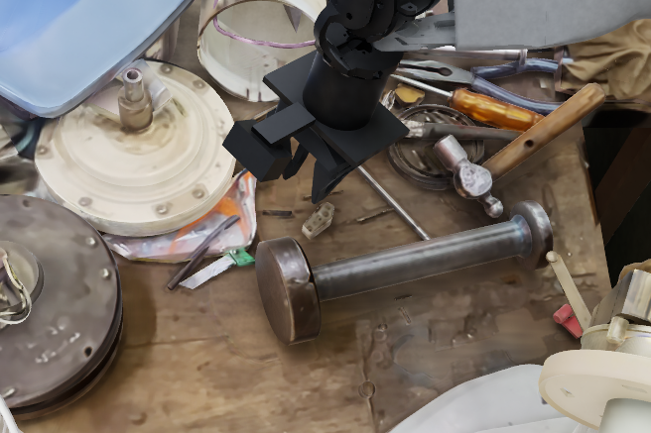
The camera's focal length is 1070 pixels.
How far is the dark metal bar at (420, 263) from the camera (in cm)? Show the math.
Actual span ≈ 25.2 cm
Endpoints: (261, 296), (553, 237)
Apparent span = √((553 − 261)² + (296 − 237)²) = 298 px
Distance from the camera = focal length × actual span ÷ apparent span = 1070 × 25.2 ÷ 298 = 90.5 cm
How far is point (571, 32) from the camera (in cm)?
71.2
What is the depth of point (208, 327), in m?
0.896
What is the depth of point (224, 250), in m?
0.918
